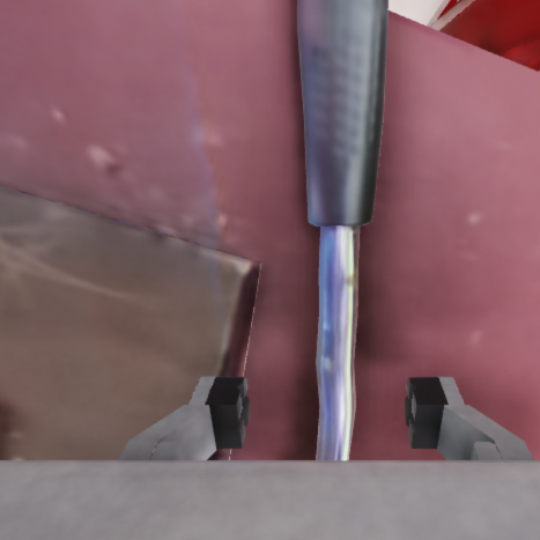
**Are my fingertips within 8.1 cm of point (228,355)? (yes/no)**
Yes.

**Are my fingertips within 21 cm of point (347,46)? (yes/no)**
Yes.

